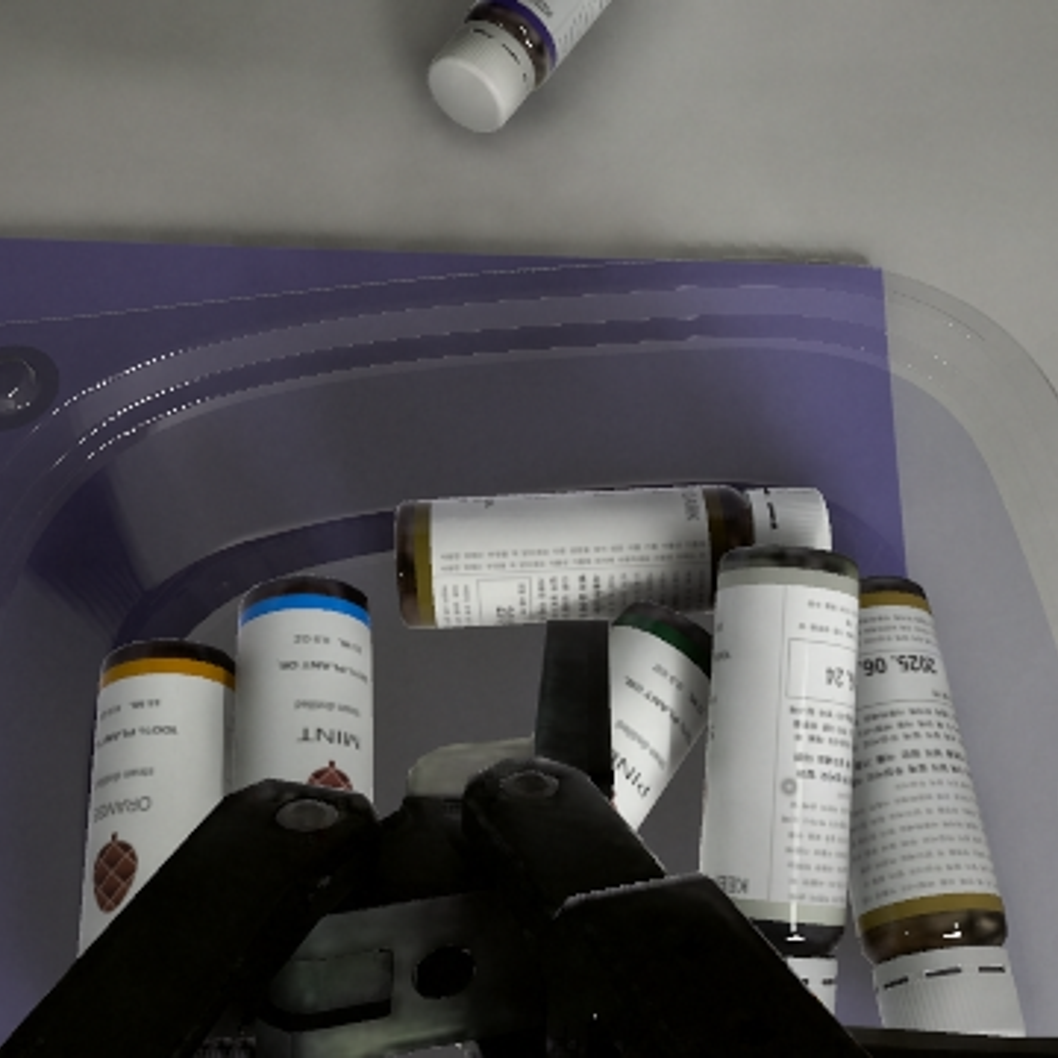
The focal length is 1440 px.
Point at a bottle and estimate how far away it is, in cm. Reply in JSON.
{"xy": [809, 683], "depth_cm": 22.8}
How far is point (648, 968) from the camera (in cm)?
9.3
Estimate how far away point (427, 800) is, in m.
0.131
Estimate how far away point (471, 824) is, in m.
0.120
